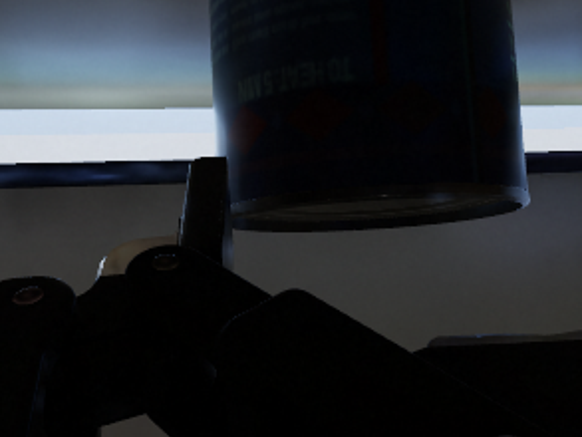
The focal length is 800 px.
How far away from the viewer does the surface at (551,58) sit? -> Approximately 47.0 centimetres.
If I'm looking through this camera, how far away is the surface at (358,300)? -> It's about 53.6 centimetres away.
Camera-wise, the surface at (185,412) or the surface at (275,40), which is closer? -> Closer: the surface at (185,412)
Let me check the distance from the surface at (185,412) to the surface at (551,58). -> It comes to 41.0 centimetres.
